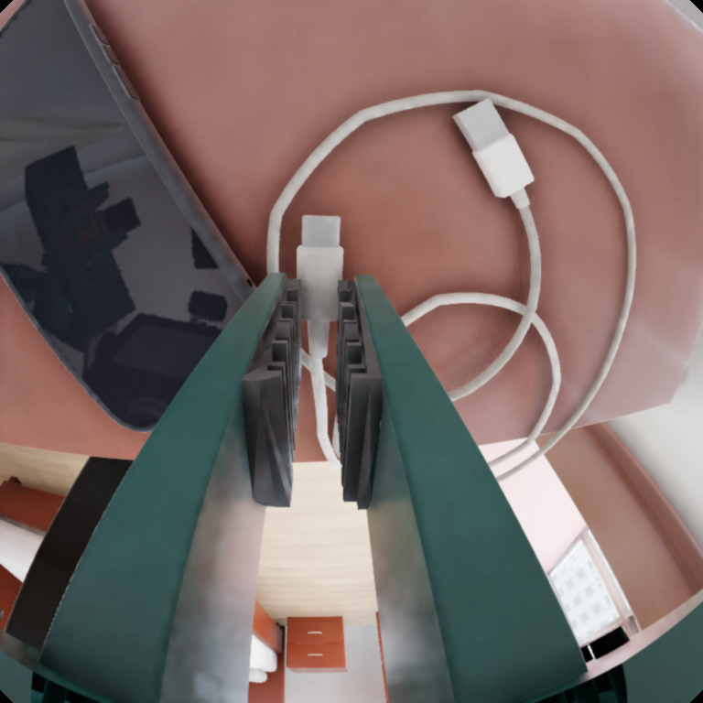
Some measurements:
offset to the white charging cable plug at (483, 116), gripper frame	1.8 inches to the right, 2.2 inches up, 0.7 inches forward
the white charging cable at (329, 146) relative to gripper	0.1 inches to the right, 1.7 inches up, 0.9 inches forward
